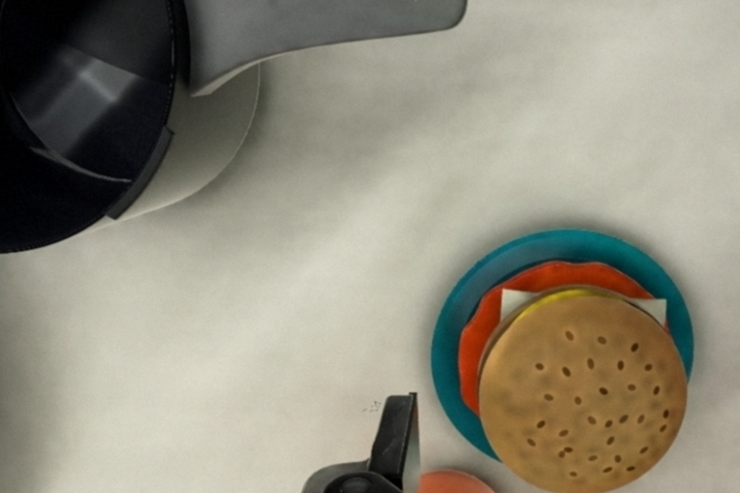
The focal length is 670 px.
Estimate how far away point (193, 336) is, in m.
0.271
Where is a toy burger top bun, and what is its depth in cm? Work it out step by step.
Position in the image: (611, 380)
Edges: (479, 396), (687, 396)
Apparent size = 687 − 479 = 208 px
True size ≈ 6.4 cm
Distance = focal length × true size ÷ apparent size = 670 × 6.4 ÷ 208 = 20.6 cm
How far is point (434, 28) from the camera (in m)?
0.171
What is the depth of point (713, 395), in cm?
27.2
